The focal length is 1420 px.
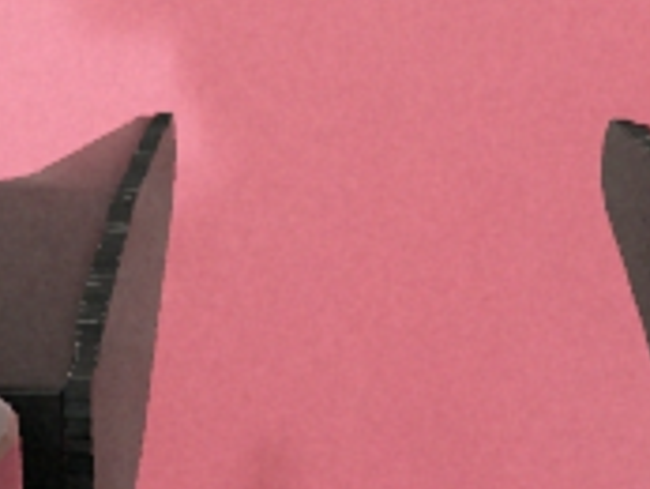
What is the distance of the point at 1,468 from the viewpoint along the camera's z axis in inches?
2.68

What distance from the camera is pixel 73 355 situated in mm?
78

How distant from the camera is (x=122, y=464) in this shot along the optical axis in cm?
9.2

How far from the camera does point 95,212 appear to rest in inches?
3.73

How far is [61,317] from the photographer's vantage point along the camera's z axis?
0.08 meters

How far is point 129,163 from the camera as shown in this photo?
10.7 centimetres

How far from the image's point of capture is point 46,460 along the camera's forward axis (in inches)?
3.02

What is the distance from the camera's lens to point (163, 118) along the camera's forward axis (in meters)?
0.13
